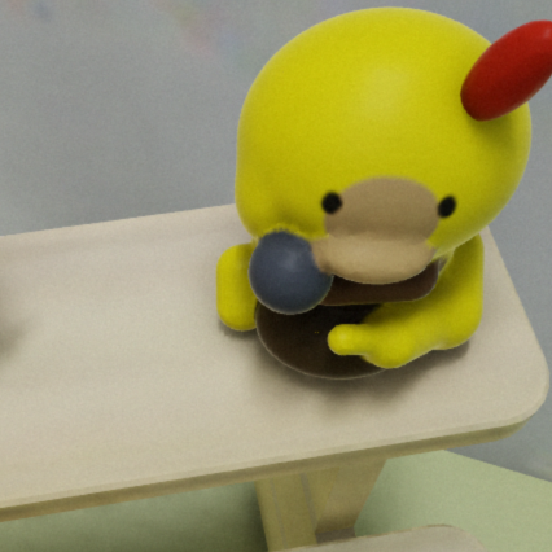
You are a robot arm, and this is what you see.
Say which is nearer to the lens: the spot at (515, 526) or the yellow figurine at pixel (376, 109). The yellow figurine at pixel (376, 109), I think.
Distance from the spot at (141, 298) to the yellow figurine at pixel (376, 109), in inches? The distance is about 2.3 in.
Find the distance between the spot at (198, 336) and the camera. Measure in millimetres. Close to 137 mm.
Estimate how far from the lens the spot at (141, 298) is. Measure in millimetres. I'd say 141 mm.
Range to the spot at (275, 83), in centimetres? 10.5 cm.
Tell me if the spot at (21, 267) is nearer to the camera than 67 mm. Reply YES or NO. NO.
